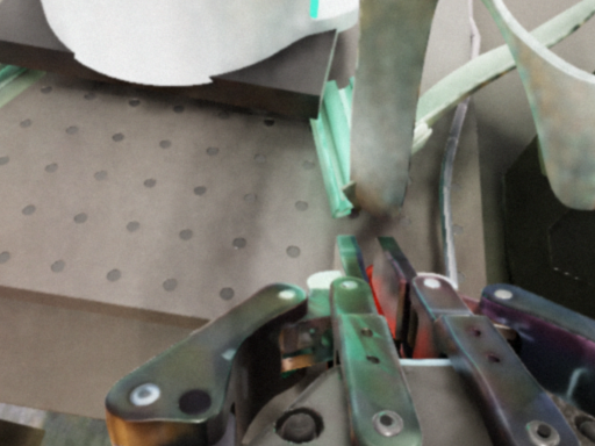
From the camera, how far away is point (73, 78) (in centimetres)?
25.6

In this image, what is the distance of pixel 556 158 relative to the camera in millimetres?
98

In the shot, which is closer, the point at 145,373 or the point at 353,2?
the point at 145,373

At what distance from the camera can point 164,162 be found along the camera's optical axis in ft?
0.75

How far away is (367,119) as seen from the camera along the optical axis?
13.9cm

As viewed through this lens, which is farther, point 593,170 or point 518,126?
point 518,126

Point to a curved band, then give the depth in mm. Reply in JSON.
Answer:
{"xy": [580, 142], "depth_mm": 90}

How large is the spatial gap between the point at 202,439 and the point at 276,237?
13.4 cm

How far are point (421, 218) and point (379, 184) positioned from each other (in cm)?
7.5

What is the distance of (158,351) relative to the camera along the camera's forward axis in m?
0.19

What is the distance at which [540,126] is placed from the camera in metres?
0.10

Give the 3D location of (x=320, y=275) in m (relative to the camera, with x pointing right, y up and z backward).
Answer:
(0.007, -0.017, -0.143)

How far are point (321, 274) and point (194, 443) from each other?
73 mm

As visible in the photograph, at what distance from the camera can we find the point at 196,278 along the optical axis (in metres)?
0.20

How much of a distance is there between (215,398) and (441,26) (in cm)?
28.9

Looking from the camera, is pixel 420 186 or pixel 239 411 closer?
pixel 239 411

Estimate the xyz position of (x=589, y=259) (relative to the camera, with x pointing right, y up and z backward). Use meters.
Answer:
(0.149, -0.019, -0.225)

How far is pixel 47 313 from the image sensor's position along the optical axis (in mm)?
200
